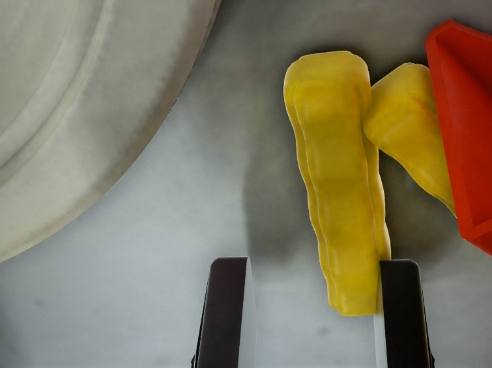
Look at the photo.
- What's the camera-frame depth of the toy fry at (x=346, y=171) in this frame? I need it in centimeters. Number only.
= 11.7
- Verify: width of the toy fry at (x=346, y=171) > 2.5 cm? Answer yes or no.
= no
